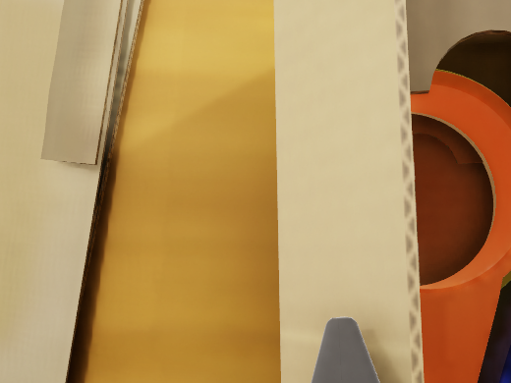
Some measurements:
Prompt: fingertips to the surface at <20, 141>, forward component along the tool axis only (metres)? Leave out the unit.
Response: 0.15

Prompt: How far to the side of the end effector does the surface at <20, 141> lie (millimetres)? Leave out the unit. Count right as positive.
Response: -126

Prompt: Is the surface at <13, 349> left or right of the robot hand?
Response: left

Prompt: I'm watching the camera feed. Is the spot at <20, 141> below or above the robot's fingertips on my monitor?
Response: above

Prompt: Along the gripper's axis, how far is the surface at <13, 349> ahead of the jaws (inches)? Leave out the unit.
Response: 3

